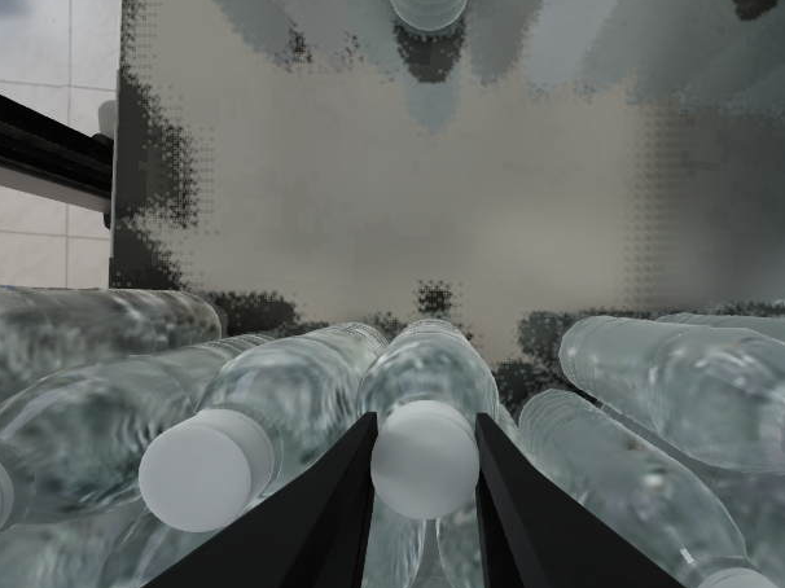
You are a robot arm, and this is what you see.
forward TCP travel left to the water bottle @ 691,374 (centimeters) = 3.7
the water bottle @ 691,374 side relative to gripper (left/right) = right
